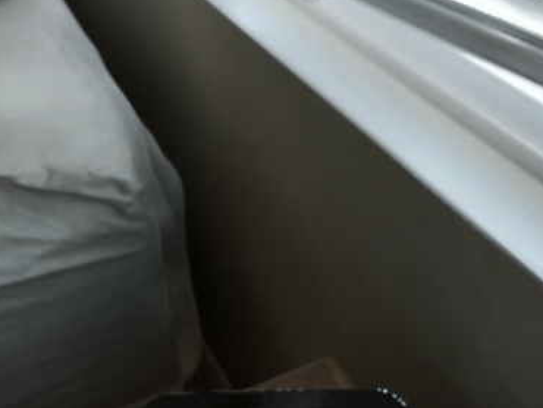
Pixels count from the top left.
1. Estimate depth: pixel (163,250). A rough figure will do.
~76 cm
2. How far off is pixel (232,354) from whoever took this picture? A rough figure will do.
~114 cm
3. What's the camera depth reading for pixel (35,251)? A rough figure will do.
~65 cm
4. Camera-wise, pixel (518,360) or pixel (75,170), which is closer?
Pixel (518,360)
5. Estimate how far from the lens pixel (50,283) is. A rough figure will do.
~66 cm
